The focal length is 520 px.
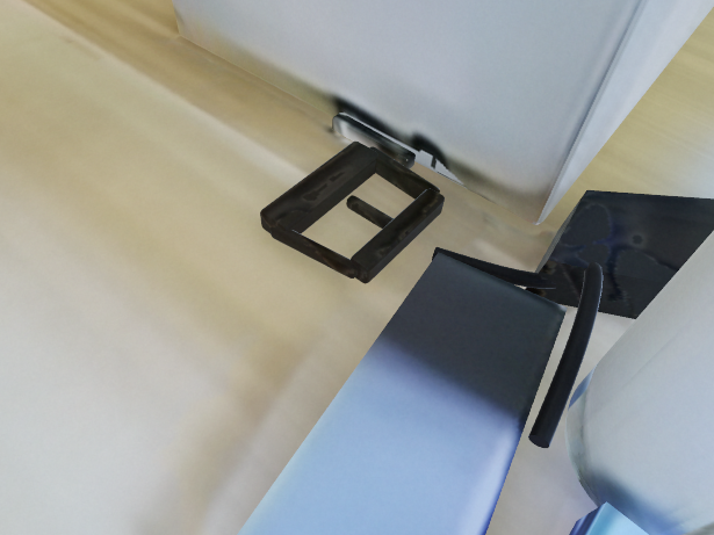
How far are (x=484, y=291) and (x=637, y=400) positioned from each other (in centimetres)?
6.6

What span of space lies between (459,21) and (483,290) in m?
0.114

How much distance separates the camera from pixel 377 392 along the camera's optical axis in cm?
17.0

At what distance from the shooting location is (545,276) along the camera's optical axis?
8.66 inches

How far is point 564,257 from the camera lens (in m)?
0.213

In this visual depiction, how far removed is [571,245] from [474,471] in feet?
0.350

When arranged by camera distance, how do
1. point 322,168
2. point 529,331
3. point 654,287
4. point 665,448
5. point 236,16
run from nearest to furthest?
1. point 665,448
2. point 529,331
3. point 654,287
4. point 322,168
5. point 236,16

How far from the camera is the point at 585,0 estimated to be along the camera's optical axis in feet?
0.605

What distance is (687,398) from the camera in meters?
0.129

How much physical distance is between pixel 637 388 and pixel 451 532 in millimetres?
65

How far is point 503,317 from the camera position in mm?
191

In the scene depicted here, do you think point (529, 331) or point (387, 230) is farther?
point (387, 230)

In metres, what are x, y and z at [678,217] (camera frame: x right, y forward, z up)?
(0.140, 0.230, 0.022)

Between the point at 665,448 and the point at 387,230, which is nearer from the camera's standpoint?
the point at 665,448

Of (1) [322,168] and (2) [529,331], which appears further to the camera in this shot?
(1) [322,168]

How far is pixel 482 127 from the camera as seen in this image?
24.4 cm

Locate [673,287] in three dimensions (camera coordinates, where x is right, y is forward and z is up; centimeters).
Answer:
(8.4, 13.9, -0.5)

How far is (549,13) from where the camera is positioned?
0.195 metres

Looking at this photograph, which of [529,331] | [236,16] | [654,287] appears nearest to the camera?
[529,331]

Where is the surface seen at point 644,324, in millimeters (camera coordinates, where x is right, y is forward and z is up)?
(82, 149, -16)

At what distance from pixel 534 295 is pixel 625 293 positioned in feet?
0.156

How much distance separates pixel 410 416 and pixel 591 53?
0.147 meters

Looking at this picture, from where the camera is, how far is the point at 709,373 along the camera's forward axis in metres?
0.121
